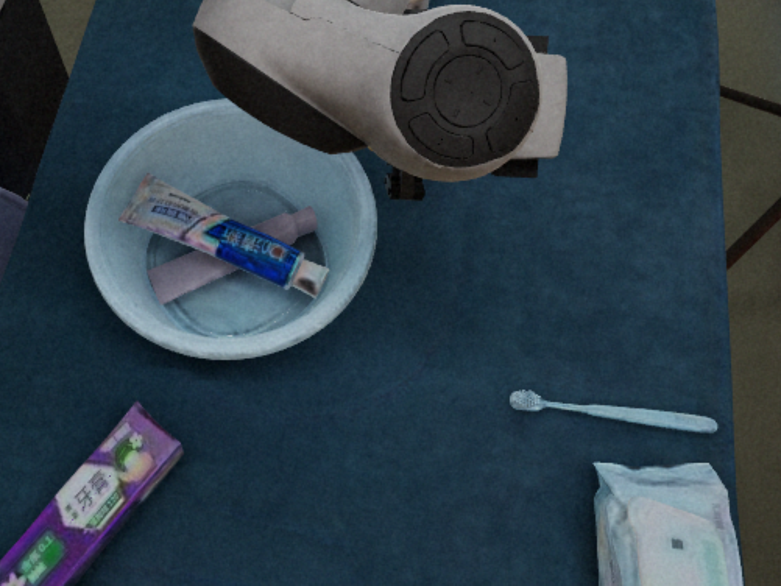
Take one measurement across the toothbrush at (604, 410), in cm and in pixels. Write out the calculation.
Physical size ≈ 18.6 cm
Opposite edges: (509, 398), (716, 424)
Apparent size = √((716 − 509)² + (424 − 398)²) = 209 px
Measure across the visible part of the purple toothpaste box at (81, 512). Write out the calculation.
Physical size ≈ 6.0 cm
Opposite edges: (58, 492), (112, 538)
Apparent size = √((112 − 58)² + (538 − 492)²) = 71 px
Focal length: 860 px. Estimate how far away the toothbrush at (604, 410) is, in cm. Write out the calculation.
Distance from the camera = focal length × physical size ÷ apparent size = 860 × 18.6 ÷ 209 = 76.5 cm
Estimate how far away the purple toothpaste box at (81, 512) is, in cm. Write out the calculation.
Distance from the camera = focal length × physical size ÷ apparent size = 860 × 6.0 ÷ 71 = 72.7 cm
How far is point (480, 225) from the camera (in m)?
0.864
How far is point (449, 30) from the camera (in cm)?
37.9
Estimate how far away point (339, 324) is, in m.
0.818
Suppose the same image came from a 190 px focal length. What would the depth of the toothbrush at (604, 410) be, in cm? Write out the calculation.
Distance from the camera = focal length × physical size ÷ apparent size = 190 × 18.6 ÷ 209 = 16.9 cm
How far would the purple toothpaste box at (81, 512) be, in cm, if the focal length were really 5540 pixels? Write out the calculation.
Distance from the camera = focal length × physical size ÷ apparent size = 5540 × 6.0 ÷ 71 = 468.2 cm
